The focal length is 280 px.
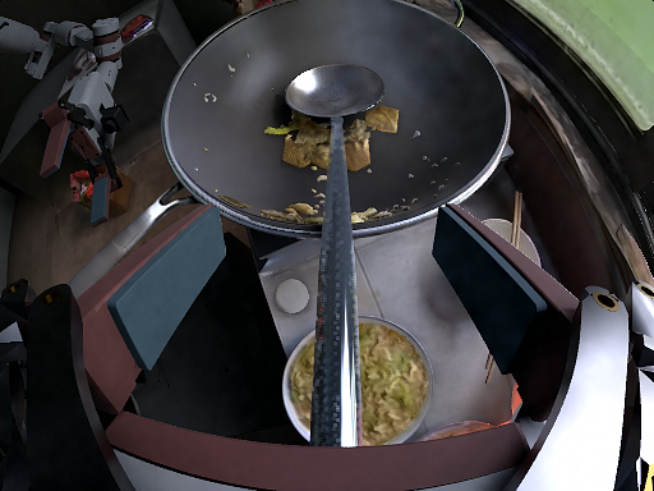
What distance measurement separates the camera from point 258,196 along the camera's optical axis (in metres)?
0.274

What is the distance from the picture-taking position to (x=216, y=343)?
69.5 cm

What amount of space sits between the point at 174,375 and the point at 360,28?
918 millimetres

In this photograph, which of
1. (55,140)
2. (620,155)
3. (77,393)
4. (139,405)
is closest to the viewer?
(77,393)

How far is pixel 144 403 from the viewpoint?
2.150 ft

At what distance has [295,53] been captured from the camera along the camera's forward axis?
338 mm

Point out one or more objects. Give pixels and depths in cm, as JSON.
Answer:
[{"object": "long steel ladle", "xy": [341, 426], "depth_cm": 8.1}]

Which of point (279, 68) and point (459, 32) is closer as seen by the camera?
point (459, 32)

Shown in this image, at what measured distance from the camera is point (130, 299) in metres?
0.047

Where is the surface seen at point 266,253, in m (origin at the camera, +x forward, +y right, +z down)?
(0.293, -0.064, 0.009)

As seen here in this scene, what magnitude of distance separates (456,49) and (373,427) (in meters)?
0.469

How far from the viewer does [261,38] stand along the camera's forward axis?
307 millimetres

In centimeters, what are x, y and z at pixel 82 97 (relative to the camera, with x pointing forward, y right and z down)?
(19.6, -27.1, -16.4)

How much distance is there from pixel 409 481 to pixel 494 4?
585 millimetres

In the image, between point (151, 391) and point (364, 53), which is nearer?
point (364, 53)

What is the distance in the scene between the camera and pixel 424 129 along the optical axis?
0.306 meters

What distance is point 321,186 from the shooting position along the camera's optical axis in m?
0.302

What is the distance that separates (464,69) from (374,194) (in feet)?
0.630
